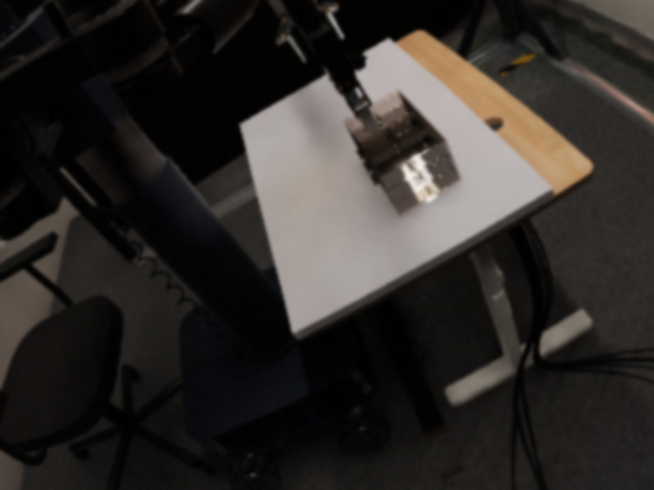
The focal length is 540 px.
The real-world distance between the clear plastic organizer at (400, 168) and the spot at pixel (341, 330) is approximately 0.55 metres.
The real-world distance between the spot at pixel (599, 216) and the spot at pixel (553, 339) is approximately 0.45 metres.
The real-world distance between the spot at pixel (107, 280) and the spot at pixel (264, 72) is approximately 1.27 metres.
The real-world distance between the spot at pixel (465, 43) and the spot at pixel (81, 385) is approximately 1.99 metres.
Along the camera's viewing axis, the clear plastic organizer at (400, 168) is 0.90 metres out.
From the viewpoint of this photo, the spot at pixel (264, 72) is 2.47 metres away.
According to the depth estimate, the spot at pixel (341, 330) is 1.33 metres from the camera.
